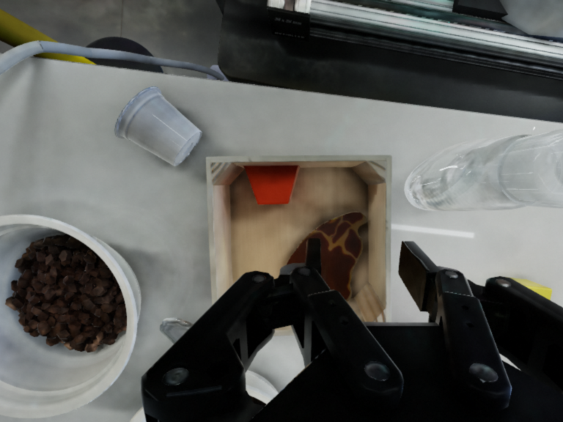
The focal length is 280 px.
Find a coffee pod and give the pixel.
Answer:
(165, 135)

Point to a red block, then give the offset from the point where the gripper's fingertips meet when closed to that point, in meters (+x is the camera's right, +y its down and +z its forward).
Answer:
[281,179], offset (-0.045, -0.050, 0.057)

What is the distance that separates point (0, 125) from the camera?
280 mm

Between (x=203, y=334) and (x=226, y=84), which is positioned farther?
(x=226, y=84)

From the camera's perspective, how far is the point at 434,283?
0.386ft

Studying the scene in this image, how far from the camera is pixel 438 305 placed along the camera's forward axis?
0.323ft

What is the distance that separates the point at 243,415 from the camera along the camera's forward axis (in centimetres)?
7.1

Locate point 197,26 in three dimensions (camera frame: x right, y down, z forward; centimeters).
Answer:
(-30.1, -68.5, 109.8)

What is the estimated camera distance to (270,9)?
0.251 m

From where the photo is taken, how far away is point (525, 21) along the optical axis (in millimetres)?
223

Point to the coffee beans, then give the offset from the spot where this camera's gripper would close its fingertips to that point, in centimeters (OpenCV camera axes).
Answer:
(31, 267), offset (-26.0, 2.4, 11.0)

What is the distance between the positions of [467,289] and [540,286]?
0.673 feet

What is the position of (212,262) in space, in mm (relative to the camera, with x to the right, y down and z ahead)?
(-47, 37, 210)

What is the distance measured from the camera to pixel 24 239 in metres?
0.262

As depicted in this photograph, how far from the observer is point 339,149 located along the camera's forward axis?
256mm

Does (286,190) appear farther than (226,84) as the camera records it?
No

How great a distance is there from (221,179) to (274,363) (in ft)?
0.617

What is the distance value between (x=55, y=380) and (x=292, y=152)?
27.6cm

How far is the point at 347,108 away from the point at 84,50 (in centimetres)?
25.4
